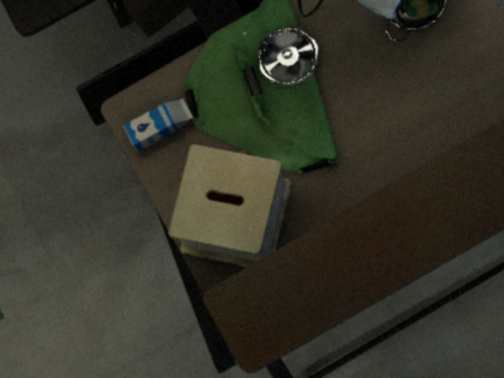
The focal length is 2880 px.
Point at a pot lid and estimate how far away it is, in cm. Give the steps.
Position in the image: (281, 68)
Opposite edges: (266, 78), (309, 34)
Size in pixels = sqrt((309 - 266)^2 + (78 - 34)^2) = 62 px
True size: about 9.9 cm
Depth = focal length * true size / size in pixels = 2880 * 9.9 / 62 = 459.9 cm
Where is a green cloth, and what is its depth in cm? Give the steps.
Position in the image: (263, 128)
Opposite edges: (192, 115), (315, 77)
Size in pixels = sqrt((315 - 192)^2 + (115 - 77)^2) = 129 px
True size: about 20.5 cm
Depth = focal length * true size / size in pixels = 2880 * 20.5 / 129 = 457.7 cm
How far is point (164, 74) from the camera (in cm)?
462.2
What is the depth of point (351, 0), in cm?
458.5
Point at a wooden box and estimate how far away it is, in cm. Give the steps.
Position in the image: (195, 219)
Opposite edges: (216, 260), (244, 150)
Size in pixels = sqrt((244 - 216)^2 + (260 - 150)^2) = 114 px
True size: about 18.0 cm
Depth = focal length * true size / size in pixels = 2880 * 18.0 / 114 = 454.7 cm
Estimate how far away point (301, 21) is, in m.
4.594
